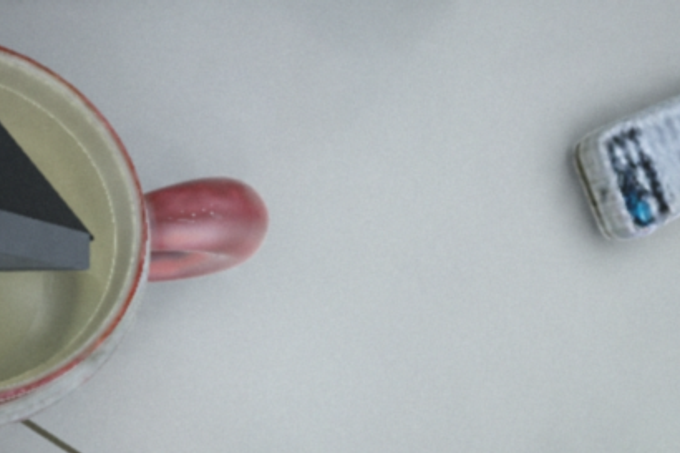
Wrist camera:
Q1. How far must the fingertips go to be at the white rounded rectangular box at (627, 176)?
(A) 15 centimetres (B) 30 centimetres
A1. B

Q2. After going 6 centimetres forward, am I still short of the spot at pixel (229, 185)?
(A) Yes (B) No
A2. A

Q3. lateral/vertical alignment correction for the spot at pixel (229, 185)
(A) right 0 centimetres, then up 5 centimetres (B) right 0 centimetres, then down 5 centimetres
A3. A

